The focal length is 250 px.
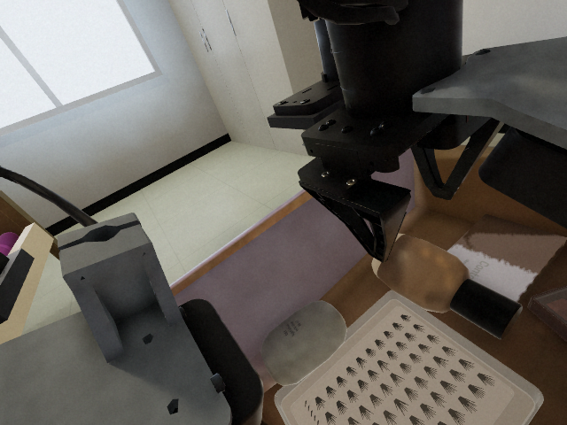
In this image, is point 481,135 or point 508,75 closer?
point 508,75

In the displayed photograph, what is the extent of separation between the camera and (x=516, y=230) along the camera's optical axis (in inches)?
8.86

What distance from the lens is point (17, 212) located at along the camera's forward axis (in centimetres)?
114.6

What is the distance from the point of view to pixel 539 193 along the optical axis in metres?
0.08

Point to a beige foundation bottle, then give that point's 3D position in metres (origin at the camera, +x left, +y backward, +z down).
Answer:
[409,277], at (-0.103, -0.200, 0.053)

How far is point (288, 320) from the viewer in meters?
0.21

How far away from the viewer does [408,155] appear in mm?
276

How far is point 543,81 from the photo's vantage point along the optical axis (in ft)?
0.27

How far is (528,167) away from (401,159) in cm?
20.0

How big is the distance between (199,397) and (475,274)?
0.763 feet

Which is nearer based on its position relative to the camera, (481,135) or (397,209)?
(397,209)

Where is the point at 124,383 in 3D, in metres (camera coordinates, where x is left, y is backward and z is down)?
(0.039, -0.060, 0.042)

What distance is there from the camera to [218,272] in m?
0.17

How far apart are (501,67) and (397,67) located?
3.7 centimetres

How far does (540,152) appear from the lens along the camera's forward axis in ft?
0.25

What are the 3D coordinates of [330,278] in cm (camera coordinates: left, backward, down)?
(-4.9, -25.4, 6.8)

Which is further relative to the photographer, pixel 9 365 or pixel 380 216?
pixel 380 216

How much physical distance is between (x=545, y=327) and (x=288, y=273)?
0.624ft
